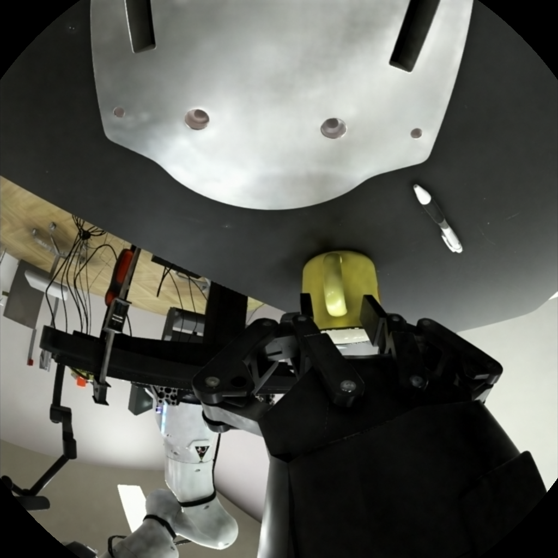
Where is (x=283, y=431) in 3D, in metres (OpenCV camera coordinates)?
(0.001, 0.046, 0.061)

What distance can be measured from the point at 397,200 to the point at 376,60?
0.123 meters

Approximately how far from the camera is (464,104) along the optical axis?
0.081m

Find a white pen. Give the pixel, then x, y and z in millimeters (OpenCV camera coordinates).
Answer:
[438, 219], at (137, -51, 166)

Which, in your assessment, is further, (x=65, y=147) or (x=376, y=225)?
(x=376, y=225)

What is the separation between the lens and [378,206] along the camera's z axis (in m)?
0.178

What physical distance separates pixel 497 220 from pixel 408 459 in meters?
0.262

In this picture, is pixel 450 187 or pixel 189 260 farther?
pixel 189 260

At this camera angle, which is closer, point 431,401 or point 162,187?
point 431,401

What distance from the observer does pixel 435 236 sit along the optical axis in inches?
8.13

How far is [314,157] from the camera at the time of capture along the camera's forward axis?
0.119m

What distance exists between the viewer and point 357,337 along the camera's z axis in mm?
273

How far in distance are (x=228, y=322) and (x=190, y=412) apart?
20.8cm

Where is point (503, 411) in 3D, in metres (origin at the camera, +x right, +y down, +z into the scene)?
(1.354, 0.798, 0.797)

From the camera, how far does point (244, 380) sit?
79 millimetres

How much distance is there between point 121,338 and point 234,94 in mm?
363

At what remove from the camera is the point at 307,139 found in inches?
4.28

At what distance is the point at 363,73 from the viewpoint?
71 mm
